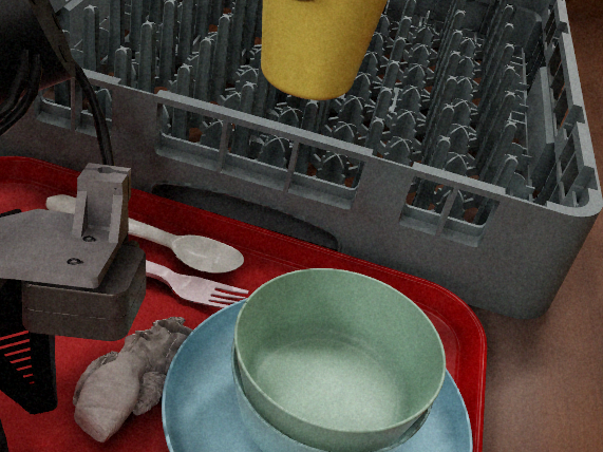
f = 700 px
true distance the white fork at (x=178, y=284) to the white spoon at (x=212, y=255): 41mm
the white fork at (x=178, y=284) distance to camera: 490mm
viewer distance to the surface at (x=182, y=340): 435mm
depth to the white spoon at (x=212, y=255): 519mm
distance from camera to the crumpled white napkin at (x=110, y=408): 388mm
